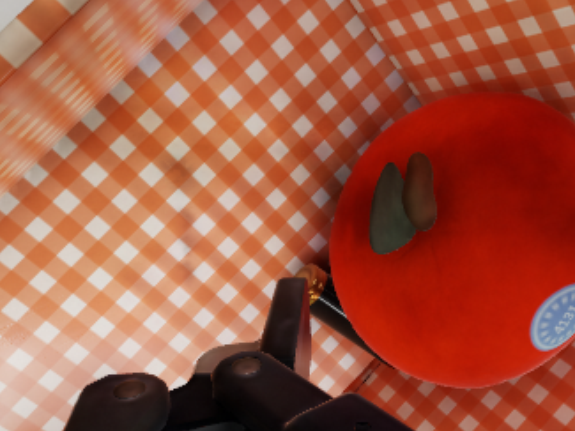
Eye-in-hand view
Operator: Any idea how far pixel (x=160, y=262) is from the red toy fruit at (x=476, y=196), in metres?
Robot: Around 0.095 m
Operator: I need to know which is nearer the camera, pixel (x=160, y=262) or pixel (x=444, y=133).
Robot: Pixel (x=444, y=133)
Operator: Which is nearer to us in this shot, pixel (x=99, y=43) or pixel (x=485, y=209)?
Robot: Pixel (x=99, y=43)
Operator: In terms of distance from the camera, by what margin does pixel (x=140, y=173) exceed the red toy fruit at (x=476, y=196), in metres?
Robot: Around 0.032 m
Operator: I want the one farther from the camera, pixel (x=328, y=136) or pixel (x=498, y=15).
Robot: Pixel (x=328, y=136)
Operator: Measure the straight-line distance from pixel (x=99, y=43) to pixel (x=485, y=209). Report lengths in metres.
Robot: Around 0.094 m
